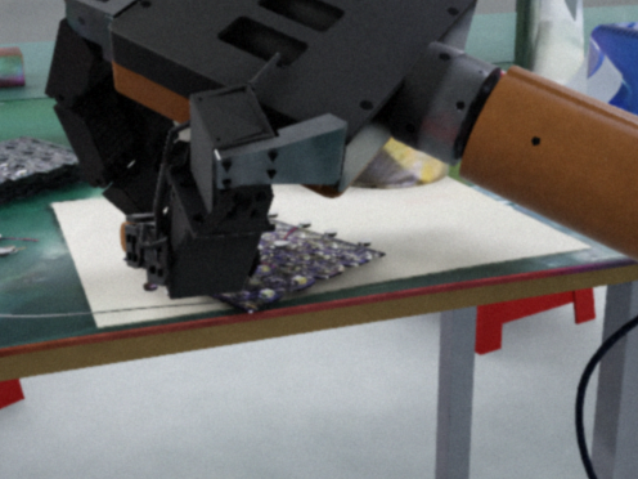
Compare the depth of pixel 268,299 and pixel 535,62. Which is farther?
Pixel 535,62 is further away.
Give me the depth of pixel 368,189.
Around 63.7 cm.
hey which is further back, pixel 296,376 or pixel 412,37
Pixel 296,376 is the farther one.
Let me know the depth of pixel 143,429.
178.7 cm, roughly.
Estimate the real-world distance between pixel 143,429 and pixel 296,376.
Somewhere around 37.0 cm.
